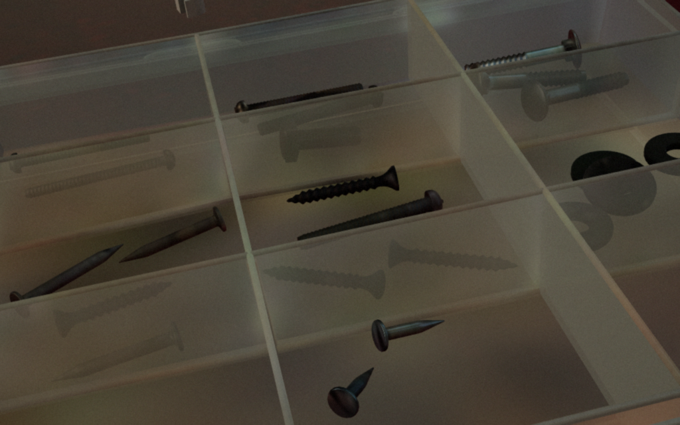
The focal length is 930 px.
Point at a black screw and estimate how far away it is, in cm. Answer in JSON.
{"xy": [339, 189], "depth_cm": 22.2}
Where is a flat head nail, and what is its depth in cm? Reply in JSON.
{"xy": [180, 235], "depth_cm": 21.3}
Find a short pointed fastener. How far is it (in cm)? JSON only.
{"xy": [401, 331], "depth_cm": 18.2}
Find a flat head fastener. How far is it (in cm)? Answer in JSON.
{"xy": [48, 286], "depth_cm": 20.2}
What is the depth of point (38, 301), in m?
0.166
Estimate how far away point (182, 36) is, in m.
0.246
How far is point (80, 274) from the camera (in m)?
0.207
